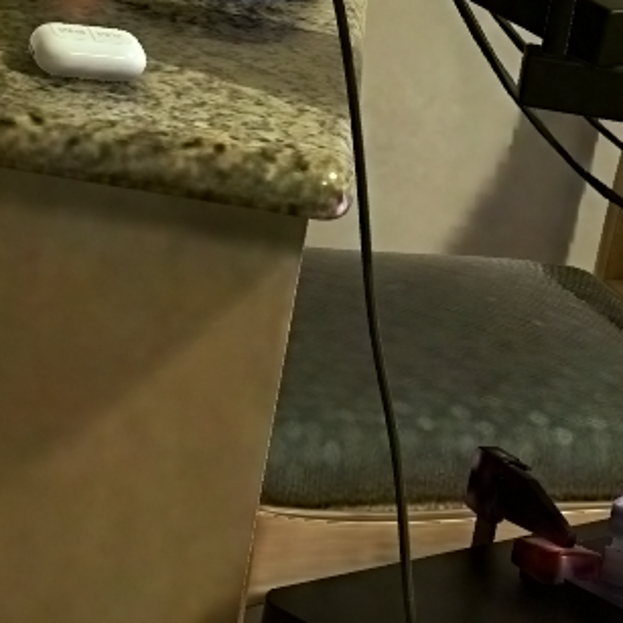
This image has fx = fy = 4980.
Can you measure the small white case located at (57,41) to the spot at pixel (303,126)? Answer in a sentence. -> The real-world distance between the small white case located at (57,41) and the spot at pixel (303,126) is approximately 14 cm.
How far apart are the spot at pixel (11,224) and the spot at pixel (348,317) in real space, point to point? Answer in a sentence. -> The real-world distance between the spot at pixel (11,224) and the spot at pixel (348,317) is approximately 79 cm.
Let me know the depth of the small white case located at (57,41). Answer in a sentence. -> Along the camera's viewing axis, the small white case located at (57,41) is 261 cm out.
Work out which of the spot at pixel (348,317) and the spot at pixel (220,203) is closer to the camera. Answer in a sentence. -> Measured from the camera, the closer of the spot at pixel (348,317) and the spot at pixel (220,203) is the spot at pixel (220,203).
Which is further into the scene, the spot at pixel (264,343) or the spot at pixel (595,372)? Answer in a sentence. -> Given the spot at pixel (264,343) and the spot at pixel (595,372), the farther one from the lens is the spot at pixel (595,372).
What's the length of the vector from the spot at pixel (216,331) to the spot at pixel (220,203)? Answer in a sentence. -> As the crow flies, the spot at pixel (216,331) to the spot at pixel (220,203) is 8 cm.
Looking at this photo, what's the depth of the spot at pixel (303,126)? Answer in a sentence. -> The distance from the camera to the spot at pixel (303,126) is 260 cm.
